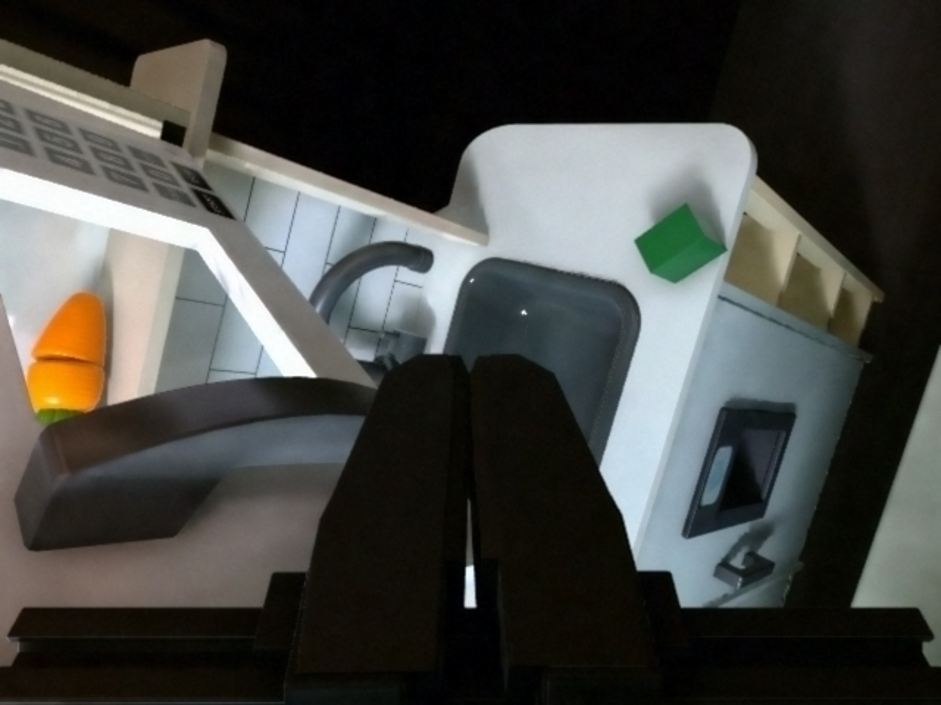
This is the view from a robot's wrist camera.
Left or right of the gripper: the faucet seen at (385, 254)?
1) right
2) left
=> 2
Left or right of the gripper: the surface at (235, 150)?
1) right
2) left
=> 2
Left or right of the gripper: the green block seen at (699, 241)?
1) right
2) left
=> 1
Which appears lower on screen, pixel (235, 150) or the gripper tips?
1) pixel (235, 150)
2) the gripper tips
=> 2
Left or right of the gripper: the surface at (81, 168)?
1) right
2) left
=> 2
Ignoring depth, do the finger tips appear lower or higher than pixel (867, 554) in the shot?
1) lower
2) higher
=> 2
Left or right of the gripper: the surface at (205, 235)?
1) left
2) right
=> 1
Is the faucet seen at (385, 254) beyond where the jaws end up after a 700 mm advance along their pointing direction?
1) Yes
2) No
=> 2
